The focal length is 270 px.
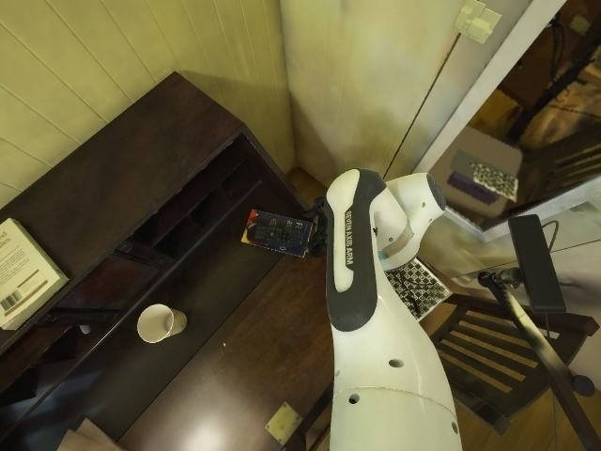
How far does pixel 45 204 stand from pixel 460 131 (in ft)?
3.451

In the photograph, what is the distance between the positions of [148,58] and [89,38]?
0.131 meters

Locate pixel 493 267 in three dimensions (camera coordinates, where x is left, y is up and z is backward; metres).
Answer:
(-0.840, -0.182, -1.167)

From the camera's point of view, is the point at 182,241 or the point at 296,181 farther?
the point at 296,181

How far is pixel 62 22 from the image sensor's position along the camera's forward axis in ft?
1.673

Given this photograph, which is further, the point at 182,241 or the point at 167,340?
the point at 182,241

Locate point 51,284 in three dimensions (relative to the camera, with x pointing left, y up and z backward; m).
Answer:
(0.486, -0.115, -0.523)

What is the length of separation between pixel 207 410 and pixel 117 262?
44.3 cm

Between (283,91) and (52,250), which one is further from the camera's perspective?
(283,91)

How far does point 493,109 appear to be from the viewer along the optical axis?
64.9 cm

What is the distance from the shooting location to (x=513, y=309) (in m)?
0.540

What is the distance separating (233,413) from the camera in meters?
0.705

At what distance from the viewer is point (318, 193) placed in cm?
174.6

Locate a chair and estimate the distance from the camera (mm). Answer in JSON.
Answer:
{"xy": [486, 397], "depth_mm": 623}

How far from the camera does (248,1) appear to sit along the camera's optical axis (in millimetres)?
784

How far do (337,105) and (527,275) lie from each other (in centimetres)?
85.8

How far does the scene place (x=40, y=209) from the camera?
599 mm

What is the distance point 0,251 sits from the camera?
549 mm

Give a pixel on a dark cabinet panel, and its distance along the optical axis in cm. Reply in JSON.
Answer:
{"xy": [125, 277], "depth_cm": 69.0}
